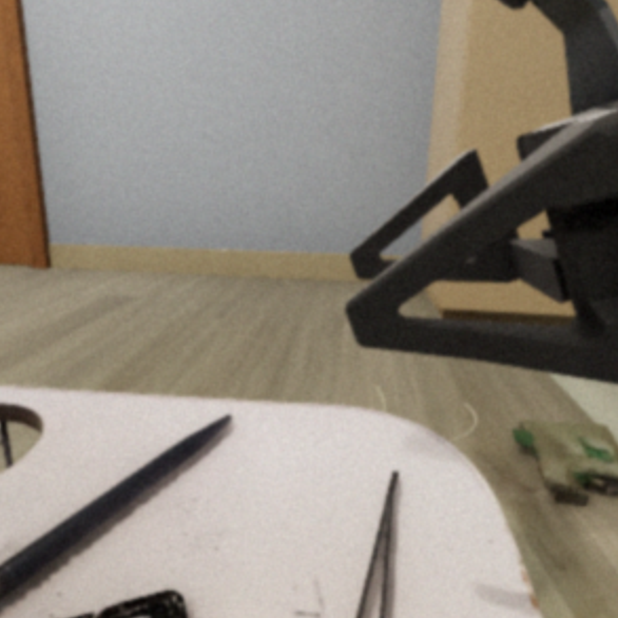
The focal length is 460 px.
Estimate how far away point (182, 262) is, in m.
1.768
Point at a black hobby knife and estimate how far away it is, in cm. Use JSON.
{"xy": [72, 530], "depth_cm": 15.5}
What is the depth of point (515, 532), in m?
0.493
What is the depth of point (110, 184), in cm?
175.9
